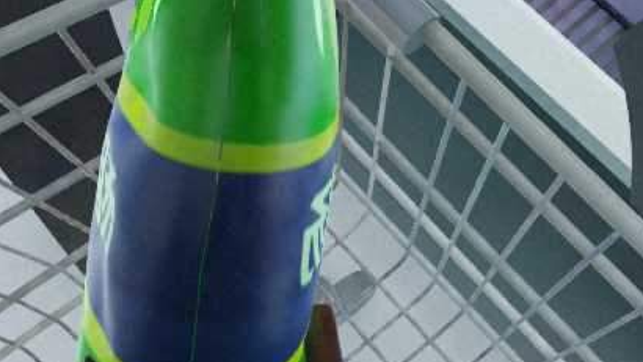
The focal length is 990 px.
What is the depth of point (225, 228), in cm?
14.2
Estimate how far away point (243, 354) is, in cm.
15.3
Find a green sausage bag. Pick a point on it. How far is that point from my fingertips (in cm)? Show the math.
Where the fingertips would meet: at (217, 345), depth ~ 19.5 cm
Green sausage bag: at (232, 93), depth ~ 13.4 cm
Ahead = object depth - fingertip depth = 13.4 - 19.5 = -6.1 cm
Right of the fingertips ~ 0.4 cm
Down from the fingertips ~ -4.4 cm
Distance = sqrt(ahead**2 + right**2 + down**2) = sqrt((-6.1)**2 + 0.4**2 + (-4.4)**2) = 7.5 cm
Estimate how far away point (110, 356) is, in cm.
16.1
